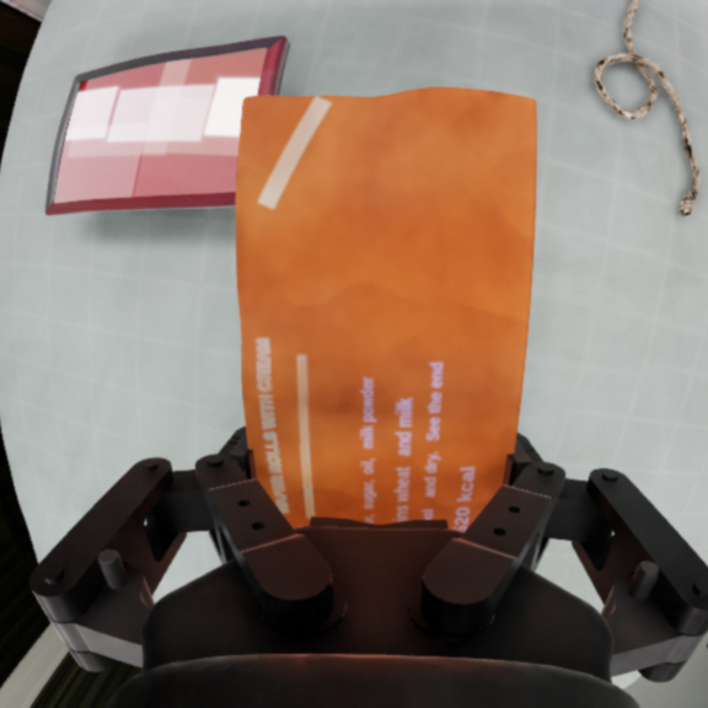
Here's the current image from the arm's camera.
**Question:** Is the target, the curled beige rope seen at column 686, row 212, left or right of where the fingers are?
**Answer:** right

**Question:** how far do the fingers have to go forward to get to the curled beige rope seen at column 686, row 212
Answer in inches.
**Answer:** 2.9 in

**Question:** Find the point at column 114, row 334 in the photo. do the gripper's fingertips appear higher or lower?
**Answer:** lower

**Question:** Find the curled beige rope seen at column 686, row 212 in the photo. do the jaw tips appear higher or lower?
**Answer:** lower

